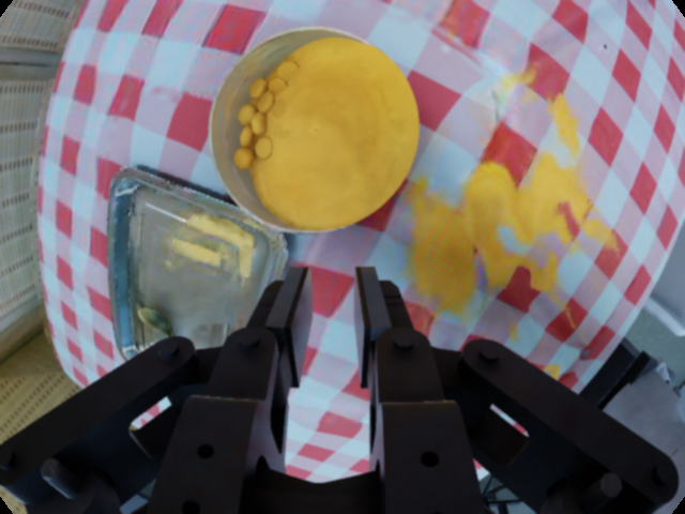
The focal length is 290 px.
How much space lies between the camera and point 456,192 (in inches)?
7.74

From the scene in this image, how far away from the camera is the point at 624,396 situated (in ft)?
0.77

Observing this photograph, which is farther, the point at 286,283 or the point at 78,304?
the point at 78,304

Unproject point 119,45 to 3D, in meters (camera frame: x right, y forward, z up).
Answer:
(-0.215, 0.163, 0.204)

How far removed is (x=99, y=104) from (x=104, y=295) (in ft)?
0.72

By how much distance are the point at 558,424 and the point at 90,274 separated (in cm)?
41.2

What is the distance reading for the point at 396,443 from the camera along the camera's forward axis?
0.03 m

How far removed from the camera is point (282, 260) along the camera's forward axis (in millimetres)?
208

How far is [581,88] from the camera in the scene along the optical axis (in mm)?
151

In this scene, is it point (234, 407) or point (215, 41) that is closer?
point (234, 407)

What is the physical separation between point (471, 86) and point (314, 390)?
12.16 inches

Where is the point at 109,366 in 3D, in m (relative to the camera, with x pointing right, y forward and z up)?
(-0.357, 0.317, -0.168)

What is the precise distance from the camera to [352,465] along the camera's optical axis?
0.33 metres

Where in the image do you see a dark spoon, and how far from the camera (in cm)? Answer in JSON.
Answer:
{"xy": [150, 318], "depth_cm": 25.5}

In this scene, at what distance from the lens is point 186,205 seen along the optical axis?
21.6 cm

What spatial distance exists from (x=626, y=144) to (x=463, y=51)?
0.18m

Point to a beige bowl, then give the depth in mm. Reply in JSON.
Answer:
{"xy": [222, 149], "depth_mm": 154}

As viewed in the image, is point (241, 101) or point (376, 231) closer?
point (241, 101)

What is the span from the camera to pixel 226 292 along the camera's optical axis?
0.793ft
